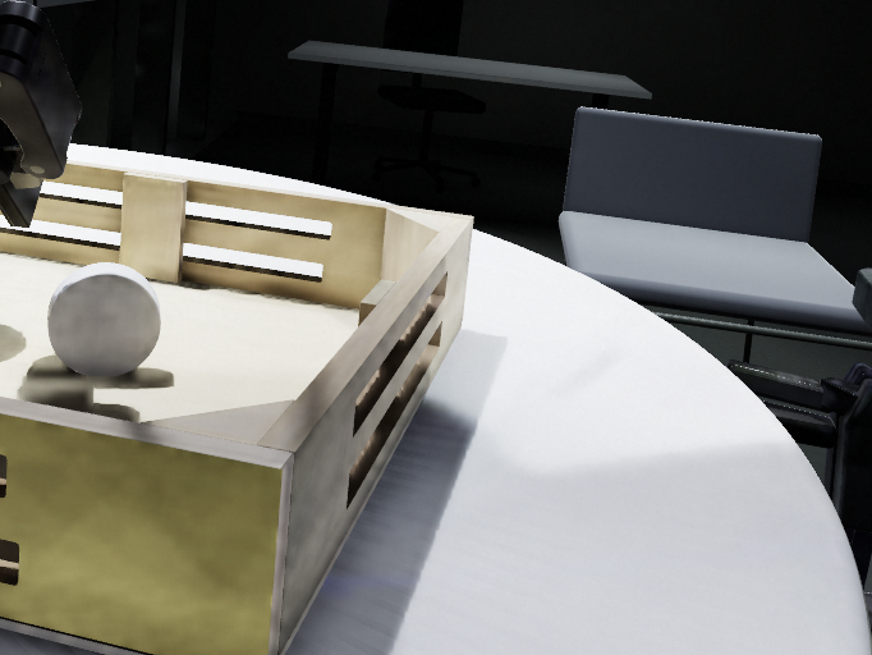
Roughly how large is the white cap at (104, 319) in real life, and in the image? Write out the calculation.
Physical size ≈ 4.0 cm
Edges: (104, 262), (104, 375)
Size in pixels = 375 - 262 = 113 px
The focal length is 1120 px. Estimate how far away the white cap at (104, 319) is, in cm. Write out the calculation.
Distance from the camera = focal length · physical size / size in pixels = 1120 · 4.0 / 113 = 39.6 cm
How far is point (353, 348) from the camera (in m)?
0.305
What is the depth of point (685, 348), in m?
0.503
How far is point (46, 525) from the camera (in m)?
0.245
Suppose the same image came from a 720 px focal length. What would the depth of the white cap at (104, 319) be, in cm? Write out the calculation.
Distance from the camera = focal length · physical size / size in pixels = 720 · 4.0 / 113 = 25.5 cm
